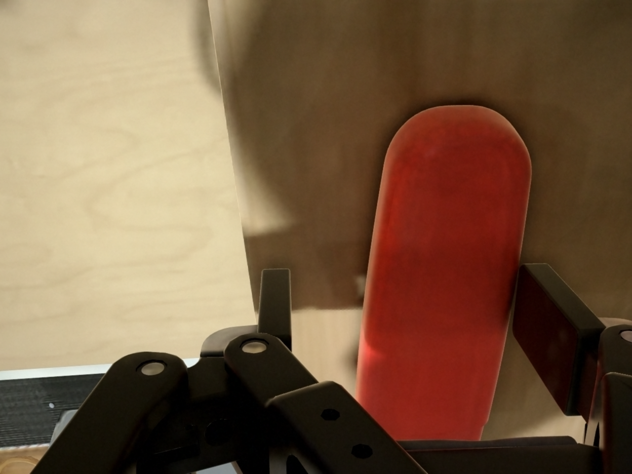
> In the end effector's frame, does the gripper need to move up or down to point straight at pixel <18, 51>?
For pointing at pixel <18, 51>, the required vertical shift in gripper coordinates is up.
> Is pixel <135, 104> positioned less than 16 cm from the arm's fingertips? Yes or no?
yes
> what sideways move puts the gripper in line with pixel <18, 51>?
It's 12.1 cm left.
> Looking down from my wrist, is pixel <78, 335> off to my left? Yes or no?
yes
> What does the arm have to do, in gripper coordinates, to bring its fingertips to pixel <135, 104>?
Go 8.5 cm left, 3.9 cm up and 7.4 cm forward.
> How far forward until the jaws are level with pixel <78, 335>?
That'd be 10.1 cm.
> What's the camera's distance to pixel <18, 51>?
About 21.0 cm from the camera.
